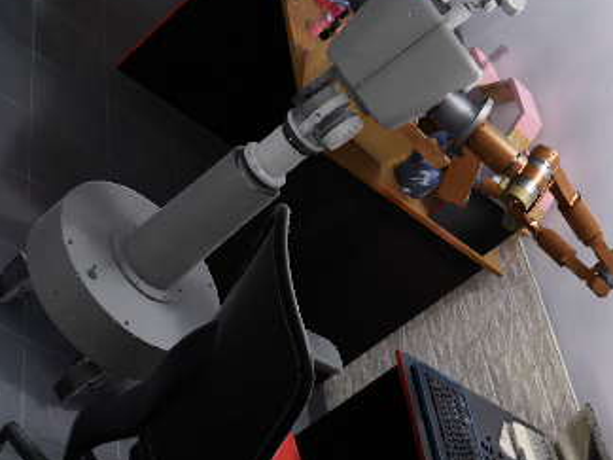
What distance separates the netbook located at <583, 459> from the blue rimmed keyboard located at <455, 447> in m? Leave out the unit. 0.48
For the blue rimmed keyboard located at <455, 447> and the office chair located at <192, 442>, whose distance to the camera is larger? blue rimmed keyboard
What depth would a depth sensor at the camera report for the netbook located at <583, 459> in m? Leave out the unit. 3.28
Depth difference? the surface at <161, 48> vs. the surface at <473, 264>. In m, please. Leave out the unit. 0.73
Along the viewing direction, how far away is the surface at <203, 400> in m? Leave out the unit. 2.51
